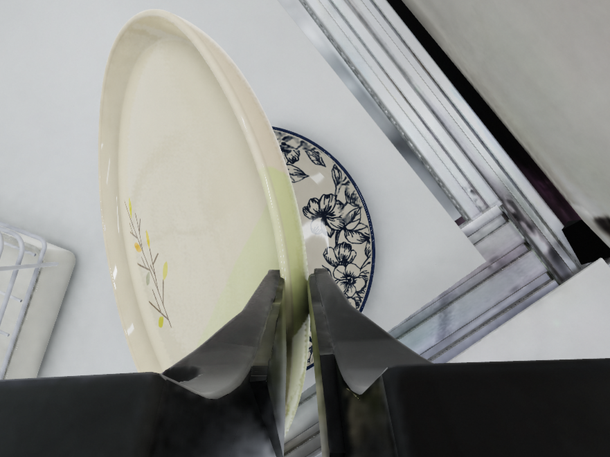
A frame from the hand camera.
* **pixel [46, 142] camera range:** 44.9 cm
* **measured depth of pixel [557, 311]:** 36.3 cm
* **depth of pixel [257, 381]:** 7.3 cm
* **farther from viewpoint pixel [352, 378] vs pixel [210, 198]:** pixel [210, 198]
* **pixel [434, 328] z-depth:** 39.9 cm
